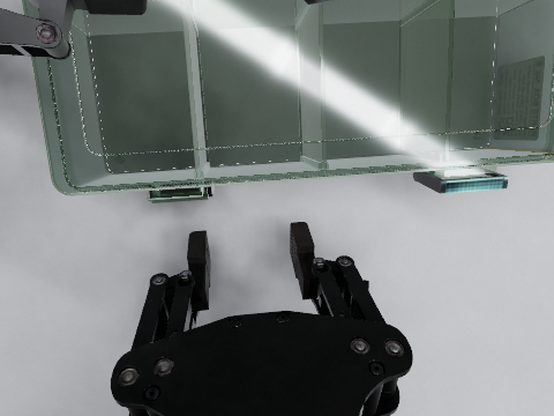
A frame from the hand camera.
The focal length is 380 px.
please estimate depth for point column 513, row 228
Reply in plain English.
Looks like 20.8 centimetres.
Am I right that point column 79, row 331 is closer to the camera than point column 286, row 410, or not?
no
Please report the distance between the lens and point column 364, row 251. Reply in plain English.
Close to 20.1 centimetres.
I'd like the distance from the camera to point column 21, row 231. Reply in plain English.
17.8 centimetres or so.
Quick one: depth of point column 36, row 390? Reply in plain English.
Roughly 19.4 centimetres from the viewpoint.
how far away is point column 436, row 383 from the camera in this shot
Reply in plain English.
Estimated at 22.1 centimetres.
Point column 436, row 383 from point column 513, row 228, distance? Reply in plain English.
The distance is about 9.7 centimetres.
